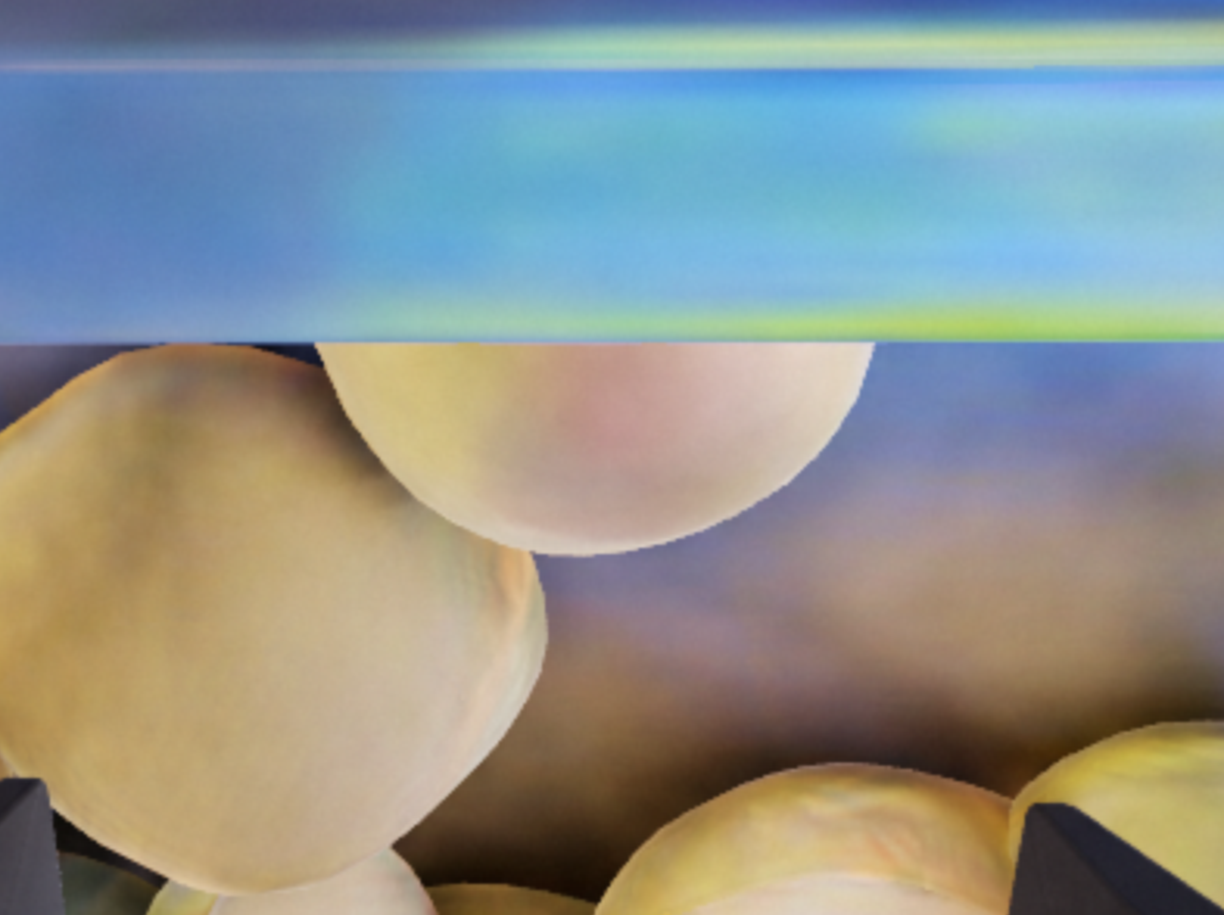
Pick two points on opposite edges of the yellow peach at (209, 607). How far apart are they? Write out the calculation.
True span ≈ 5.9 cm
Endpoints: (7, 426), (432, 806)
Span in the image = √((432 − 7)² + (806 − 426)²) = 570 px
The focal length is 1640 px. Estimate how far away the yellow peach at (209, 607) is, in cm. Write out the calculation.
Depth = focal length × true span ÷ span in the image = 1640 × 5.9 ÷ 570 = 17.0 cm
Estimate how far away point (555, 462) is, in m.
0.140
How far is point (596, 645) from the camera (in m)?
0.197
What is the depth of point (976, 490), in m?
0.179
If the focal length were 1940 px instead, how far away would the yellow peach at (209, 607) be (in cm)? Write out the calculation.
Depth = focal length × true span ÷ span in the image = 1940 × 5.9 ÷ 570 = 20.1 cm
